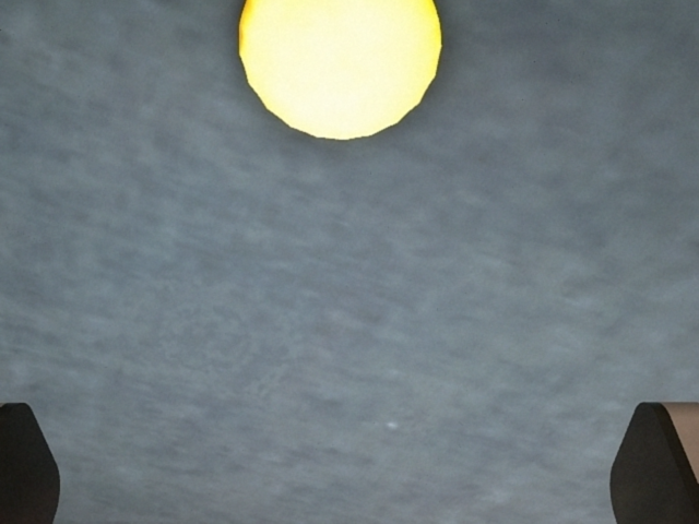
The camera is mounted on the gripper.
nearer of the spot at [366, 403] and the spot at [98, 38]: The spot at [98, 38]
closest to lens, the spot at [507, 459] or the spot at [324, 57]: The spot at [324, 57]
the spot at [696, 105] distance from lens: 0.19 m
the spot at [227, 306] depth from viewpoint: 0.24 m
estimated depth of the spot at [301, 36]: 0.16 m
